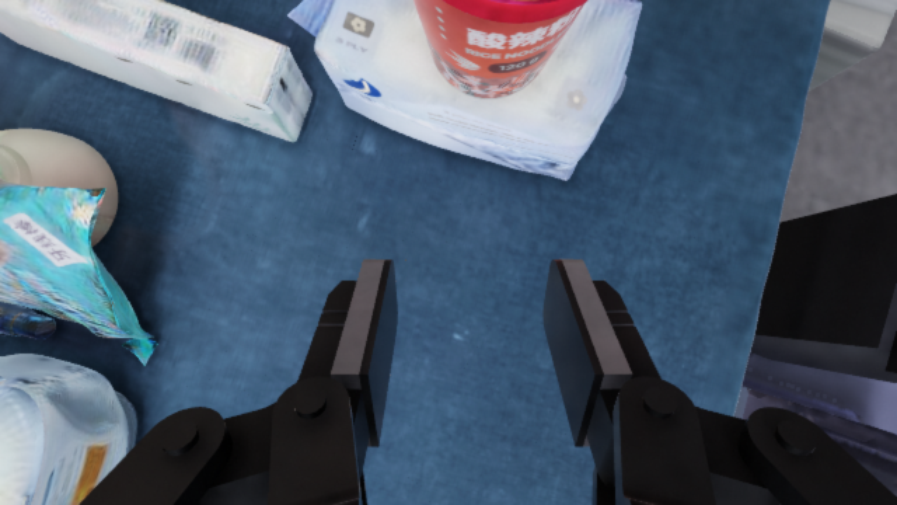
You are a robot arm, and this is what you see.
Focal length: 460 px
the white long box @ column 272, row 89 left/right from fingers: 0.129m to the left
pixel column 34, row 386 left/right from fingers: 0.257m to the left
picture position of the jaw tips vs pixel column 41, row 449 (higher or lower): higher
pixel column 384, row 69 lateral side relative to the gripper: left
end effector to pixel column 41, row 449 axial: 0.069m
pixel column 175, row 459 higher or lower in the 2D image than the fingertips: lower
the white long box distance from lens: 0.326m
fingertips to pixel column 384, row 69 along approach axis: 0.238m
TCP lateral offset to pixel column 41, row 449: 0.243m to the left
